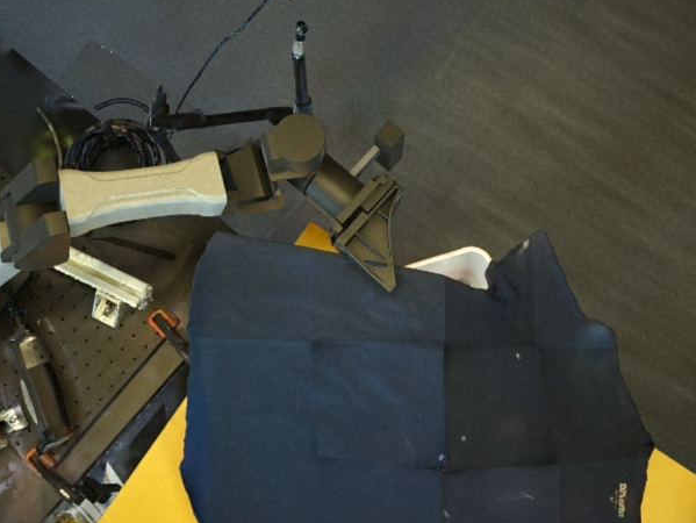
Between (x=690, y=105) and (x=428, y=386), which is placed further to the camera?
(x=690, y=105)

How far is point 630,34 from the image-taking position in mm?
2130

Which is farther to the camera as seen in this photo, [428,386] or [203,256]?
[203,256]

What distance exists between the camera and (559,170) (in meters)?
2.065

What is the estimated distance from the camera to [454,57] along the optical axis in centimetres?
213.8

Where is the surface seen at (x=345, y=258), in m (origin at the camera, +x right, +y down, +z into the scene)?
(-0.003, -0.003, 1.008)

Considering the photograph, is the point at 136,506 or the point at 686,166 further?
the point at 686,166

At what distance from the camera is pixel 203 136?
6.970ft

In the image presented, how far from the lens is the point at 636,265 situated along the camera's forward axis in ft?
6.587

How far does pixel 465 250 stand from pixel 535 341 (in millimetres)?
149

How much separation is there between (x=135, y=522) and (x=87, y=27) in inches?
56.45

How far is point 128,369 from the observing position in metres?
1.260

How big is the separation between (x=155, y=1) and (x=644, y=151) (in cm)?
128.8

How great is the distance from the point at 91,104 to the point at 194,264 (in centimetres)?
103.0

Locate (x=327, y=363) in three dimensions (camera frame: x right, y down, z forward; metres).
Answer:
(-0.025, 0.121, 1.006)

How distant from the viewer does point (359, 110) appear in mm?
2120

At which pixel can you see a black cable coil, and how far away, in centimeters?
(112, 127), 131.9 centimeters

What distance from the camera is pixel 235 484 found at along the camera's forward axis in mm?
1071
